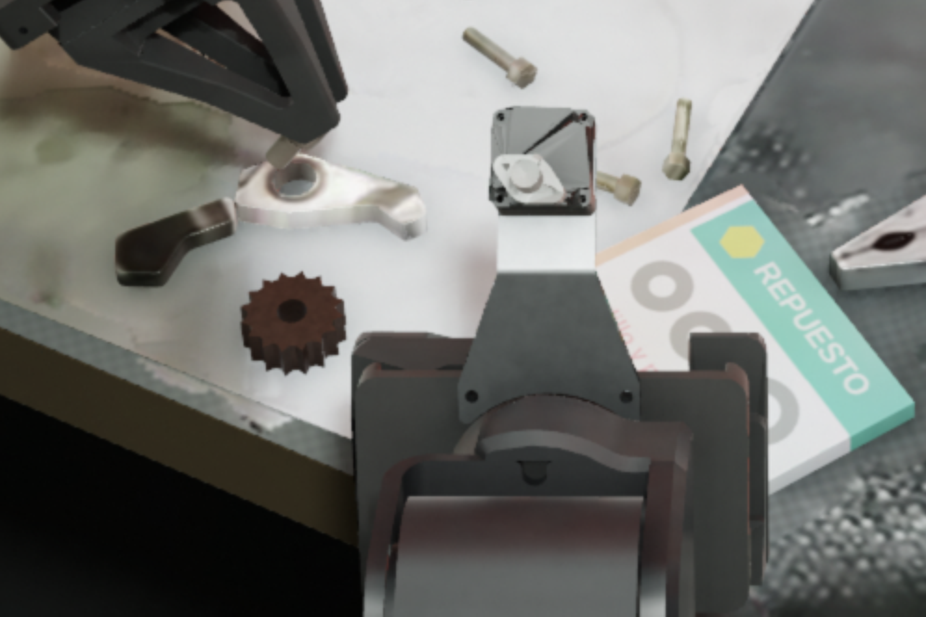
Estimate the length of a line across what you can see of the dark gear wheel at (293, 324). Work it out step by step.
Actual span: about 3.2 cm
Endpoints: (239, 324), (345, 324)
Apparent span = 345 - 239 = 106 px
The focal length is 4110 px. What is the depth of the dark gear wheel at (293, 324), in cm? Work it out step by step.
Depth = focal length * actual span / apparent span = 4110 * 3.2 / 106 = 124.1 cm
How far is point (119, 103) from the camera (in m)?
1.324
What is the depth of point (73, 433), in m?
1.979
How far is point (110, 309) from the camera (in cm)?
126.6
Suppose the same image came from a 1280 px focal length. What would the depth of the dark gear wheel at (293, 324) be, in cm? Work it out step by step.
Depth = focal length * actual span / apparent span = 1280 * 3.2 / 106 = 38.6 cm
